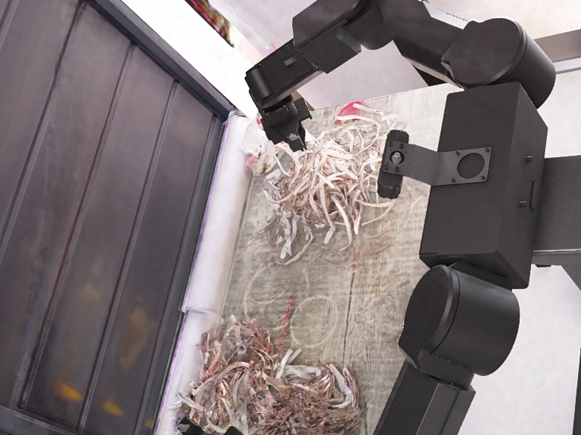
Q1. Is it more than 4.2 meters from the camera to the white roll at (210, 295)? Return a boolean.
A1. False

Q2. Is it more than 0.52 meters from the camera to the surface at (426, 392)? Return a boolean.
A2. True

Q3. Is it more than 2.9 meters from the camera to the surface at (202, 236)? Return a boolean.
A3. False

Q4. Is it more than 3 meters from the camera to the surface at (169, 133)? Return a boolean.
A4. False

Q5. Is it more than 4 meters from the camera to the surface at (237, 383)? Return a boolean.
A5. False

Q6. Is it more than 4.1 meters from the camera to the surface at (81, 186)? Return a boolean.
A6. False

